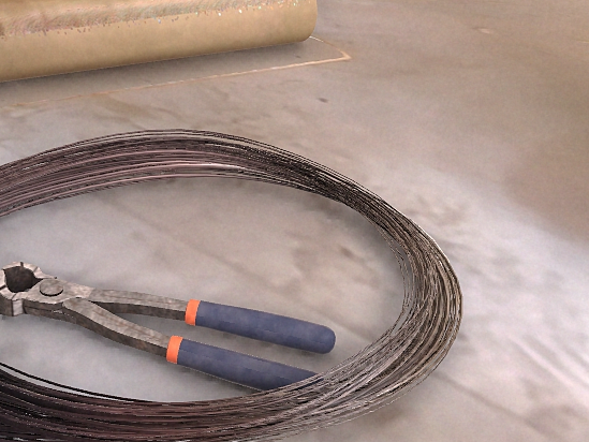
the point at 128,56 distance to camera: 687 mm
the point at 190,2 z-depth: 709 mm
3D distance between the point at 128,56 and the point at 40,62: 81 mm
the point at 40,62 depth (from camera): 638 mm
